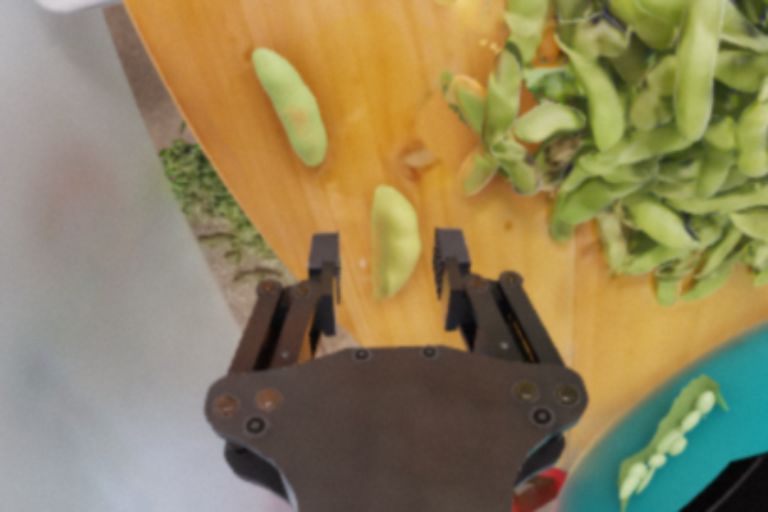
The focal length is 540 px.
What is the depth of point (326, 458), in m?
0.104
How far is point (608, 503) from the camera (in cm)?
22.0
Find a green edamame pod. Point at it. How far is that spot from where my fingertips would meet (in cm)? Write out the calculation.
Where the fingertips would meet: at (386, 245), depth ≈ 18.1 cm
Green edamame pod: at (400, 249), depth ≈ 19.8 cm
Ahead = object depth - fingertip depth = 19.8 - 18.1 = 1.7 cm
Right of the fingertips ≈ 0.5 cm
Down from the fingertips ≈ 0.3 cm
Straight-line distance = sqrt(ahead^2 + right^2 + down^2) = sqrt(1.7^2 + 0.5^2 + 0.3^2) = 1.8 cm
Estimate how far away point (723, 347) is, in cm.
24.0
